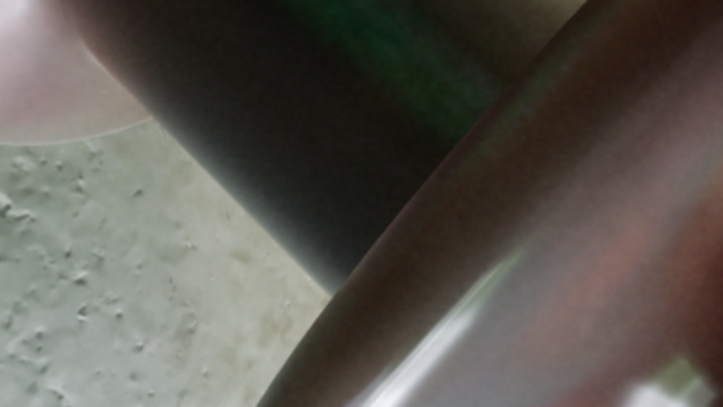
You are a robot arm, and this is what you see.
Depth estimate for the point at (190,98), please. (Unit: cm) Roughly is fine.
It's about 10 cm away.
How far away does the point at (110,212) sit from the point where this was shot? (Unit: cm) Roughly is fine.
Looks like 99 cm.
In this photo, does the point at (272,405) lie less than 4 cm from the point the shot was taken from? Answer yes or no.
No
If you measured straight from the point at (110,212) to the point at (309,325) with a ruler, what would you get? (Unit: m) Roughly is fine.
Approximately 0.50 m.
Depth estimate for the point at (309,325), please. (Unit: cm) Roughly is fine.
The point at (309,325) sits about 135 cm away.
